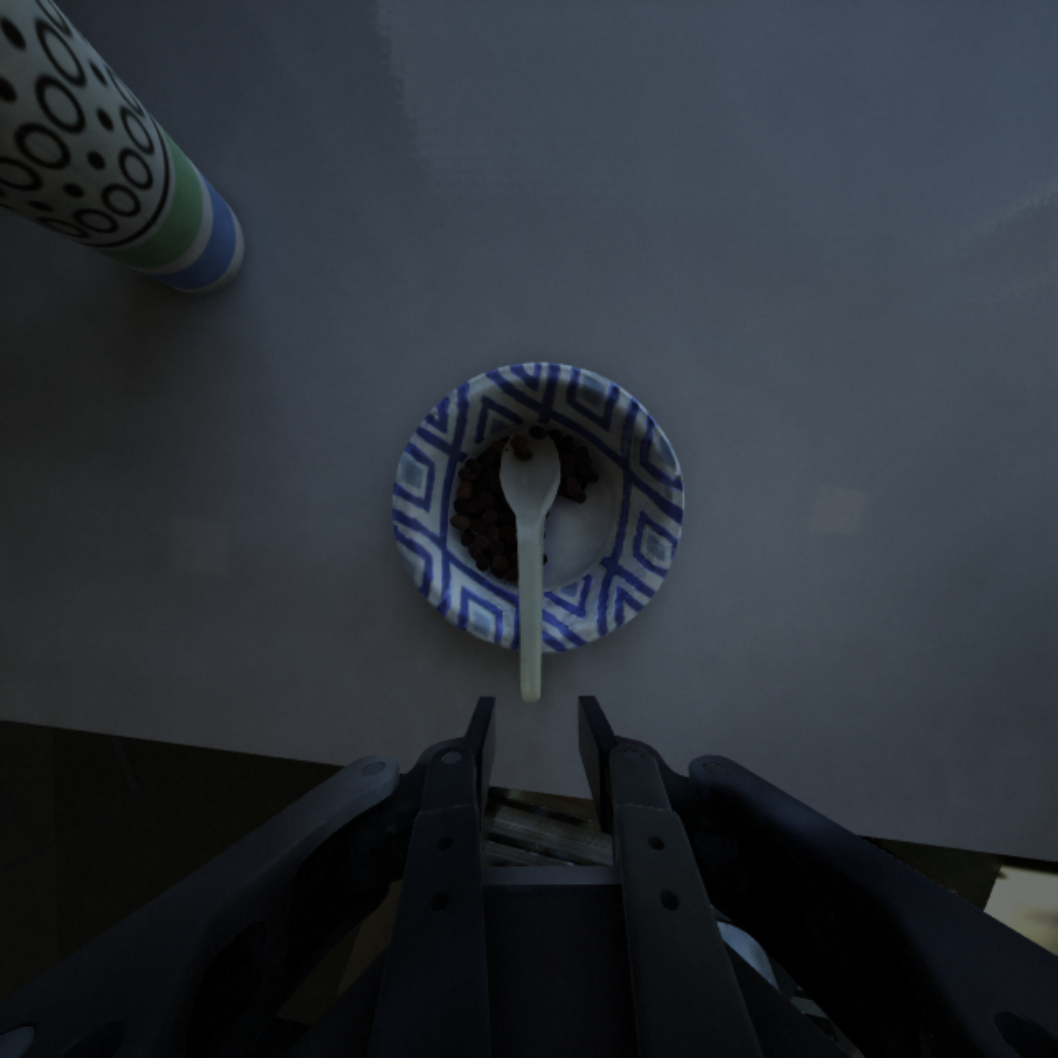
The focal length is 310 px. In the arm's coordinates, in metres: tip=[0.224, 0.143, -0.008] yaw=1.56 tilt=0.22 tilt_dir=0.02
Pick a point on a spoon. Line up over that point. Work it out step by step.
Spoon: pixel (524, 496)
Where the gripper would land: (535, 668)
Error right in the image: about -0.006 m
Error up in the image: about 0.089 m
Image right, in the arm's axes = (cos(yaw), sin(yaw)) = (cos(1.56), sin(1.56)) = (0.011, 1.000)
Image up, in the arm's axes = (-sin(yaw), cos(yaw)) = (-1.000, 0.011)
Move = error right * image right + error up * image up = -0.006 * (0.011, 1.000) + 0.089 * (-1.000, 0.011) = (-0.089, -0.005) m
New position = tip + move = (0.224, 0.143) + (-0.089, -0.005) = (0.135, 0.138) m
Distance to move = sqrt((-0.089)^2 + (-0.005)^2) = 0.089 m
Already lined up (within 0.02 m)? 0.089 >= 0.02, so no
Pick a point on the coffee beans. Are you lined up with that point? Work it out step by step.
Coffee beans: pixel (480, 534)
Where the gripper would land: (535, 668)
Error right in the image: about -0.034 m
Error up in the image: about 0.065 m
Image right, in the arm's axes = (cos(yaw), sin(yaw)) = (cos(1.56), sin(1.56)) = (0.011, 1.000)
Image up, in the arm's axes = (-sin(yaw), cos(yaw)) = (-1.000, 0.011)
Move = error right * image right + error up * image up = -0.034 * (0.011, 1.000) + 0.065 * (-1.000, 0.011) = (-0.065, -0.033) m
New position = tip + move = (0.224, 0.143) + (-0.065, -0.033) = (0.159, 0.110) m
Distance to move = sqrt((-0.065)^2 + (-0.033)^2) = 0.073 m
Lined up (within 0.02 m)? 0.073 >= 0.02, so no
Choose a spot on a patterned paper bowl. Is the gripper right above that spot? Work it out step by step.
Patterned paper bowl: pixel (647, 513)
Where the gripper would land: (535, 668)
Error right in the image: about 0.062 m
Error up in the image: about 0.080 m
Image right, in the arm's axes = (cos(yaw), sin(yaw)) = (cos(1.56), sin(1.56)) = (0.011, 1.000)
Image up, in the arm's axes = (-sin(yaw), cos(yaw)) = (-1.000, 0.011)
Move = error right * image right + error up * image up = 0.062 * (0.011, 1.000) + 0.080 * (-1.000, 0.011) = (-0.079, 0.063) m
New position = tip + move = (0.224, 0.143) + (-0.079, 0.063) = (0.145, 0.206) m
Distance to move = sqrt((-0.079)^2 + 0.063^2) = 0.101 m
Lined up (within 0.02 m)? 0.101 >= 0.02, so no
